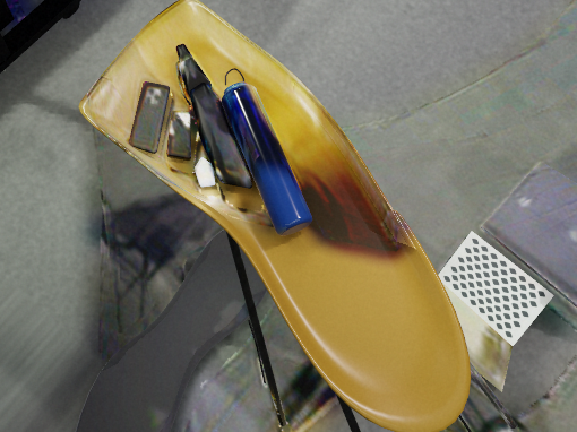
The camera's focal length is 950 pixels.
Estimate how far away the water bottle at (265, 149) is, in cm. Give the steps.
Real size ≈ 8.8 cm
Edge pixels: (245, 158), (280, 143)
Size in the image = √((280 − 245)² + (158 − 143)²) = 38 px
Depth = focal length × real size / size in the image = 950 × 8.8 / 38 = 220.0 cm
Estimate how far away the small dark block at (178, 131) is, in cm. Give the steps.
Real size ≈ 12.1 cm
Edge pixels: (178, 110), (178, 159)
Size in the image = 159 − 110 = 49 px
Depth = focal length × real size / size in the image = 950 × 12.1 / 49 = 234.6 cm
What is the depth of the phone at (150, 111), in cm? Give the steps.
Real size ≈ 17.2 cm
Edge pixels: (142, 150), (156, 83)
Size in the image = √((156 − 142)² + (150 − 83)²) = 68 px
Depth = focal length × real size / size in the image = 950 × 17.2 / 68 = 240.3 cm
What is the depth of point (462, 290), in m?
2.818
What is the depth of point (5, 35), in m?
3.067
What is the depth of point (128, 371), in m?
2.727
